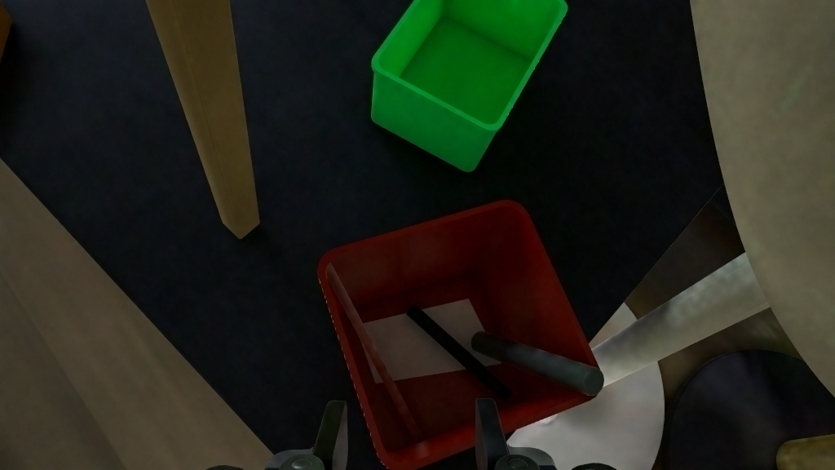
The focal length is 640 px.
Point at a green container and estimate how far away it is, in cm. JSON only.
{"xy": [488, 55], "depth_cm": 55.8}
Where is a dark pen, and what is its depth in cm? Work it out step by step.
Location: (458, 350)
Edges: (409, 307), (509, 398)
Apparent size = sqrt((509 - 409)**2 + (398 - 307)**2) = 135 px
Physical size ~ 9.2 cm
Distance from the camera = focal length * physical size / apparent size = 640 * 9.2 / 135 = 43.6 cm
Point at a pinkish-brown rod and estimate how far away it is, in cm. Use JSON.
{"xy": [407, 414], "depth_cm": 41.3}
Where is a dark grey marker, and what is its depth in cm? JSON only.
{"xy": [594, 376], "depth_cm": 35.5}
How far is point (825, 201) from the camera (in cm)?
27.0
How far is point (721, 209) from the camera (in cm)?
91.7
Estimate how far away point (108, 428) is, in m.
0.776
